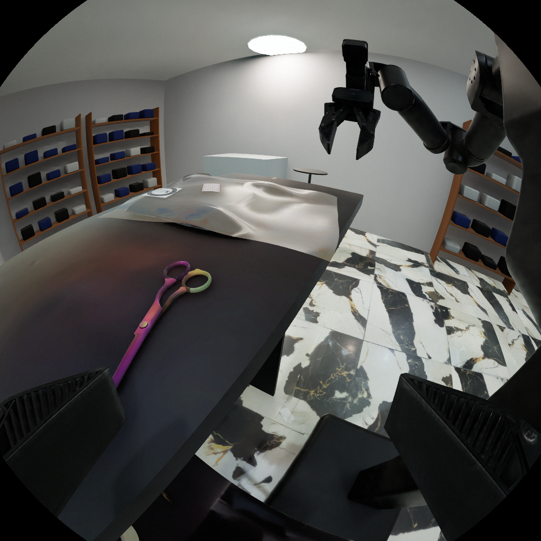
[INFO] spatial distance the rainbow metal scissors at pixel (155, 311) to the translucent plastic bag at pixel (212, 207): 6.3 inches
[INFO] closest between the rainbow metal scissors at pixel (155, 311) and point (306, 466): the rainbow metal scissors at pixel (155, 311)
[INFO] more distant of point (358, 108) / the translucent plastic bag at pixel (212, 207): point (358, 108)
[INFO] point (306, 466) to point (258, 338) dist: 36.9 inches
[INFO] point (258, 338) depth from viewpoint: 5.3 inches
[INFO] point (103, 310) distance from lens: 5.5 inches
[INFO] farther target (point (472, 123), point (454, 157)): point (454, 157)
